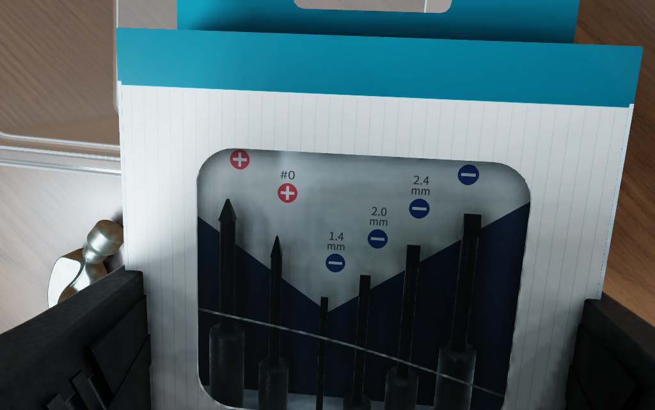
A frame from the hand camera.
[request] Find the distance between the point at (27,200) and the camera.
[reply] 0.265 metres
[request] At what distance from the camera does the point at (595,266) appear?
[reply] 0.073 metres
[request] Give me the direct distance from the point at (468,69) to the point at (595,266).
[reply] 0.037 metres
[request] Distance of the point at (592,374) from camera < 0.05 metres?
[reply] no
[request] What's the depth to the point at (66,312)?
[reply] 0.065 metres
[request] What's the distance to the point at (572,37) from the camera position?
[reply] 0.086 metres
